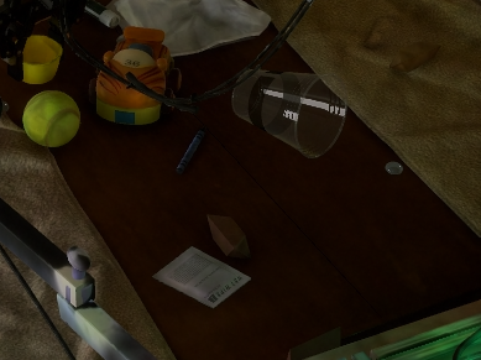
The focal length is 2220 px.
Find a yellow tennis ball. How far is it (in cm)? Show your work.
Pixel: (46, 110)
Endpoints: (22, 118), (80, 118)
Size in pixels = 80 - 22 = 58 px
Actual size ≈ 6.4 cm
Depth = focal length · actual size / size in pixels = 2220 · 6.4 / 58 = 245.0 cm
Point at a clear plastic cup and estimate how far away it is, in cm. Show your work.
Pixel: (323, 108)
Endpoints: (272, 135), (309, 74)
Size in pixels = √((309 - 272)² + (135 - 74)²) = 71 px
Actual size ≈ 8.2 cm
Depth = focal length · actual size / size in pixels = 2220 · 8.2 / 71 = 256.4 cm
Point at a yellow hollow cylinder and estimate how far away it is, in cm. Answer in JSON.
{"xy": [47, 55], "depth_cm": 259.9}
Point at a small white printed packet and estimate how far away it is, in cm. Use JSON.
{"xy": [212, 290], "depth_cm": 229.8}
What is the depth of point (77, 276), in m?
1.966
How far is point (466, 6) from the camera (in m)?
2.716
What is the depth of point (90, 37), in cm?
268.2
